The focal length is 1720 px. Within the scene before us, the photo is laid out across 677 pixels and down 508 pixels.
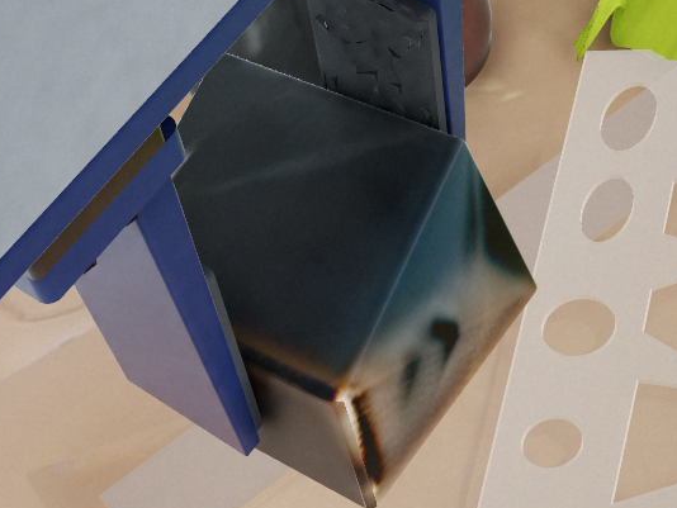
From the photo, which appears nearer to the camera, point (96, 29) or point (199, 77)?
point (96, 29)

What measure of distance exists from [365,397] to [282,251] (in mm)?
30

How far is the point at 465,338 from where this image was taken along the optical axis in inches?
11.27

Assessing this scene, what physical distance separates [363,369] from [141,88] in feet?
0.29

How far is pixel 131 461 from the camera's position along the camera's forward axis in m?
0.42

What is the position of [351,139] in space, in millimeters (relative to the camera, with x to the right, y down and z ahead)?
(2, -19, 290)

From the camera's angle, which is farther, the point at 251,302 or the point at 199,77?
the point at 251,302

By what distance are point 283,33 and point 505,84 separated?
82 mm

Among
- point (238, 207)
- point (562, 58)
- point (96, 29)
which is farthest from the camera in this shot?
point (562, 58)

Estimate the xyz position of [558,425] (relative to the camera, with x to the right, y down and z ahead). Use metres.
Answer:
(0.049, 0.038, 0.386)

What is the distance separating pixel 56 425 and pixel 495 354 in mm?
113

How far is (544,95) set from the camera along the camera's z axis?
452mm

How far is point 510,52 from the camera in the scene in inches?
18.36

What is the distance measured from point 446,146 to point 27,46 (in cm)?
12.5

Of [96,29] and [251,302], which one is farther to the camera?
[251,302]

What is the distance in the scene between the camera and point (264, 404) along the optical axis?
280 mm

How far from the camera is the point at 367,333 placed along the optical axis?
26.6 centimetres

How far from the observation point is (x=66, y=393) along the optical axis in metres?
0.44

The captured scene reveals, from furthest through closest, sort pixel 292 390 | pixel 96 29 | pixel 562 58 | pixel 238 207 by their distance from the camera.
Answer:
pixel 562 58
pixel 238 207
pixel 292 390
pixel 96 29

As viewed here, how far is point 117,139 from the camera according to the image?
18.8 centimetres

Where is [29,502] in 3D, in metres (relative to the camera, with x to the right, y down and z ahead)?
(-0.075, 0.060, 0.417)

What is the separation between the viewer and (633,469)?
373mm

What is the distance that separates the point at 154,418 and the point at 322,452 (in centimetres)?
15.1
